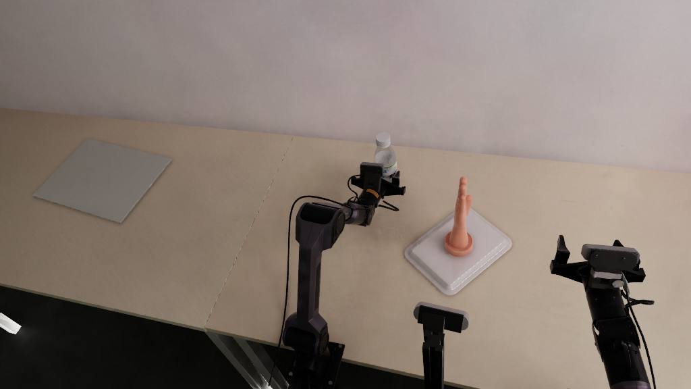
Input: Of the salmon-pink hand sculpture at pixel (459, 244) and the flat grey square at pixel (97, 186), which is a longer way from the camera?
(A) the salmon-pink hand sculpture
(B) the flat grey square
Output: (B)
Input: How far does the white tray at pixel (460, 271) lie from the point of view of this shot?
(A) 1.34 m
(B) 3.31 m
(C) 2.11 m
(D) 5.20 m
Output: (A)
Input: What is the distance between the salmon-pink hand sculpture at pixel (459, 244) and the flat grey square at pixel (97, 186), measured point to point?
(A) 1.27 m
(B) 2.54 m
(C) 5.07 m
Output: (A)
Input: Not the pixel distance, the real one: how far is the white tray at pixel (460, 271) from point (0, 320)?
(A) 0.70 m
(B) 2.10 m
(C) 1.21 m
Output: (B)
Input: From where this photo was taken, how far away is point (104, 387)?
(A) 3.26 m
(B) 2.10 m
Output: (B)
